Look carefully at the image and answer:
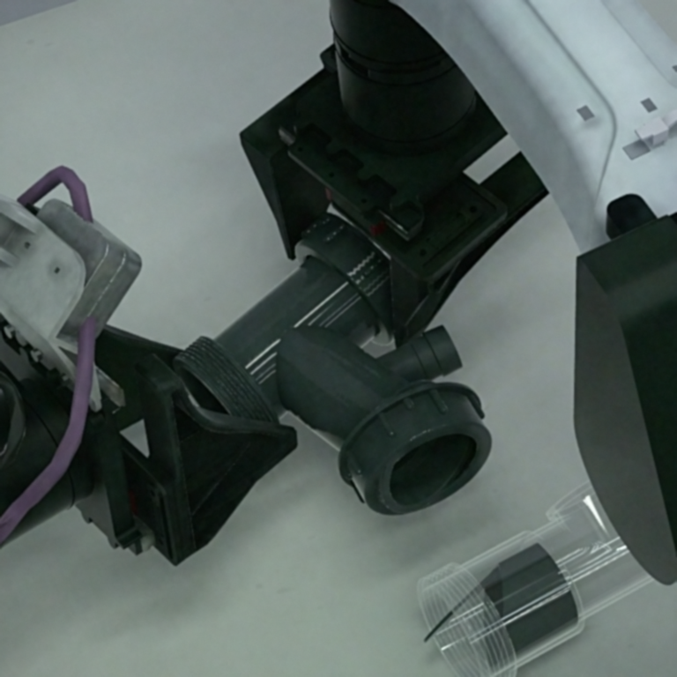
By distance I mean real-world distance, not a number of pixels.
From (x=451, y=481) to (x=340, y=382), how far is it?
0.067 metres

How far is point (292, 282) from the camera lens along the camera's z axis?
0.831 meters

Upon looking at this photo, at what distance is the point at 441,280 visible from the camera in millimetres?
806

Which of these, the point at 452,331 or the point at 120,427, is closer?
the point at 120,427

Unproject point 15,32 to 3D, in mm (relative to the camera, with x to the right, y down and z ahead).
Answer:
(-188, -179, 1061)

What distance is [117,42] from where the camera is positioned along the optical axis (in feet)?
3.445

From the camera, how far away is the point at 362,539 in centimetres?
86.7

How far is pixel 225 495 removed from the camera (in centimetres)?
80.4

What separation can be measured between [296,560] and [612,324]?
15.14 inches

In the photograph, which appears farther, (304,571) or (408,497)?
(304,571)

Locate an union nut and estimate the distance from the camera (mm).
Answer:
(405, 416), 764 mm

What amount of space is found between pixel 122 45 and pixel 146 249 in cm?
14.7

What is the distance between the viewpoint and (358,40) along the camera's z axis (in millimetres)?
716

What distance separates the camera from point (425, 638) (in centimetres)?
80.2

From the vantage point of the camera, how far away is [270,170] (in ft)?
2.669

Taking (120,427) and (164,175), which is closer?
(120,427)

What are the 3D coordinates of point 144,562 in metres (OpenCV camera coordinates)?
(-0.093, 0.107, 0.870)

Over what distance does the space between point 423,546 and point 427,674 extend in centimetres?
6.4
